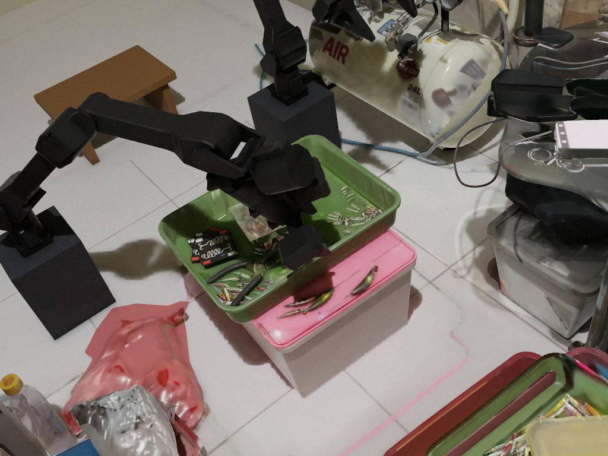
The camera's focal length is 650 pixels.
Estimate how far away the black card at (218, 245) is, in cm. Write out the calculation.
Physical size ~ 5.9 cm
Endpoints: (198, 252), (231, 241)
Size in pixels = sqrt((231 - 198)**2 + (252 - 241)**2) = 35 px
Depth = focal length * physical size / size in pixels = 650 * 5.9 / 35 = 109.6 cm
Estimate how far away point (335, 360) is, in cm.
111.0
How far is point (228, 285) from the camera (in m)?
1.076
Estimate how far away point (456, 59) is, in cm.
129.4
